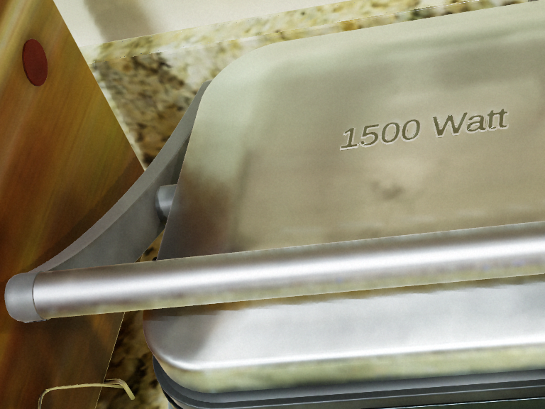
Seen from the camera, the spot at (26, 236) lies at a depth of 32.3 inches.
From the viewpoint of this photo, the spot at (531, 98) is 28.6 inches away.
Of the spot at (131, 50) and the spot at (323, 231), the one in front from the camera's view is the spot at (323, 231).
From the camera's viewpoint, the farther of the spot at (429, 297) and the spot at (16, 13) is the spot at (16, 13).
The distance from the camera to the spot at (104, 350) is 35.0 inches.
